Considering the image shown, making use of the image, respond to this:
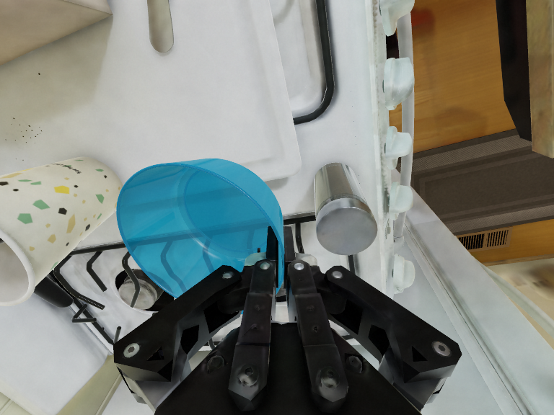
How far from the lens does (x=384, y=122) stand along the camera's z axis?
31.6cm

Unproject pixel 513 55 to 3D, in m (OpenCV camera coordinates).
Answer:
(0.293, -0.190, 0.318)

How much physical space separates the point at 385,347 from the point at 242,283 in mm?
71

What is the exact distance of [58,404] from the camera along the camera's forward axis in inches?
16.23

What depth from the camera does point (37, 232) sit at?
0.161m

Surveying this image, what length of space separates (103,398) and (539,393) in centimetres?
75.1

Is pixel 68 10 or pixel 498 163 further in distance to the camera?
pixel 498 163

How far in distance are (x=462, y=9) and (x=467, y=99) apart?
1.050 feet

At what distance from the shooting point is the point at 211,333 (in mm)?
122

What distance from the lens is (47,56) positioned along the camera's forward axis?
0.197 m

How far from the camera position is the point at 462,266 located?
51.3 centimetres

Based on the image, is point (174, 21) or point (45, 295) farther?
point (45, 295)

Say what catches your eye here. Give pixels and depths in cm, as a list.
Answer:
- knob (397, 196): 32.1 cm
- grating (322, 10): 19.8 cm

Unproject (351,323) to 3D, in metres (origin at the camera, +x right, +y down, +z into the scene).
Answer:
(0.037, 0.058, 0.127)

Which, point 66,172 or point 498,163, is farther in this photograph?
point 498,163

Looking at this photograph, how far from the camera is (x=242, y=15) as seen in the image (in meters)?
0.174

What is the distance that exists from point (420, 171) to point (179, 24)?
125.1cm

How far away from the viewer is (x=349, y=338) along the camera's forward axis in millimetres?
389
